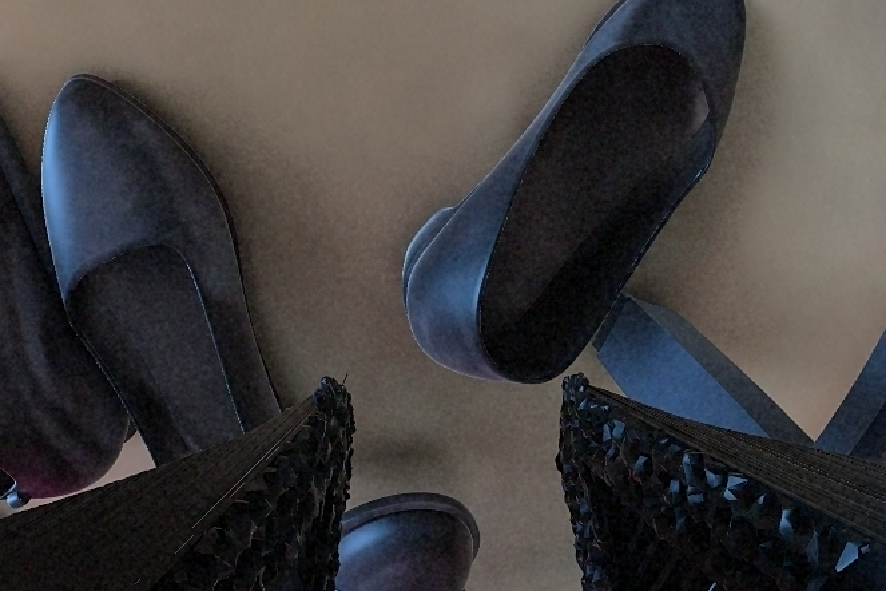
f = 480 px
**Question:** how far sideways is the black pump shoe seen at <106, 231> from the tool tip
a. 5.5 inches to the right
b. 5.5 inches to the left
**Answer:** b

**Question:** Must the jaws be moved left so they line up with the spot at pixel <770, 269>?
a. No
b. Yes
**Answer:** a

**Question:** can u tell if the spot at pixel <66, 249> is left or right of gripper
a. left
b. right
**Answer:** a

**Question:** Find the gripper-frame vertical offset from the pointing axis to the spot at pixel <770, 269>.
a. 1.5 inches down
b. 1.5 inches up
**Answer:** a

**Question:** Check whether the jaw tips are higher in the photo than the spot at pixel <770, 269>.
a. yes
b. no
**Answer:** b

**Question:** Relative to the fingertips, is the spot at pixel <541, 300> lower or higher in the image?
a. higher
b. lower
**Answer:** a

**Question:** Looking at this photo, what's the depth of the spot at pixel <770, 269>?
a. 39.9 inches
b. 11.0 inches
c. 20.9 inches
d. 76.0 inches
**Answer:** b

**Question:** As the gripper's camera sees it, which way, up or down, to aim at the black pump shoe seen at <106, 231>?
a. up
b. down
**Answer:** a

